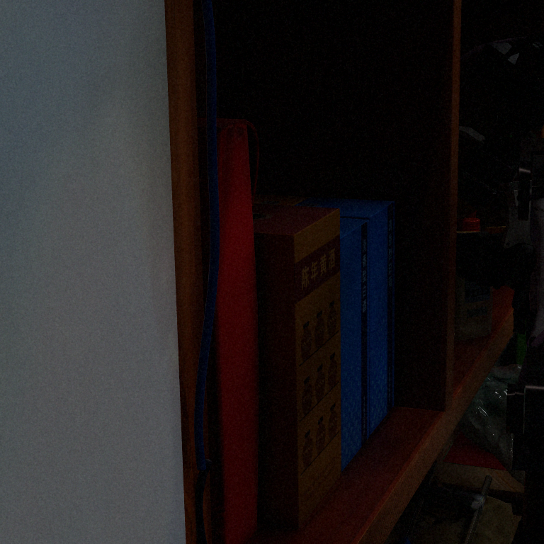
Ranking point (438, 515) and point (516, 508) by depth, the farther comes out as point (516, 508).
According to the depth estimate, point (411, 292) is 1.25 metres from the camera.
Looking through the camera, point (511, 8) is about 1.78 metres away.
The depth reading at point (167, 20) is 0.58 metres.
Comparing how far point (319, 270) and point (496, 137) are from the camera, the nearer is point (319, 270).
